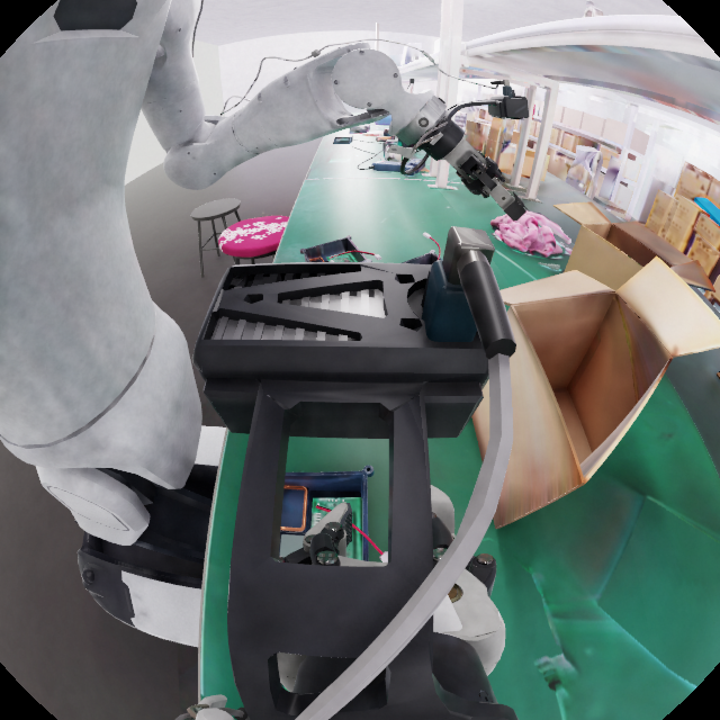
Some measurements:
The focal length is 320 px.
nearer item, the point at (581, 257) vs the round pink seat seen at (248, 237) = the point at (581, 257)
depth of the pink cloth seen at (522, 232) = 0.591 m
depth to the grey stool seen at (208, 215) = 1.665 m
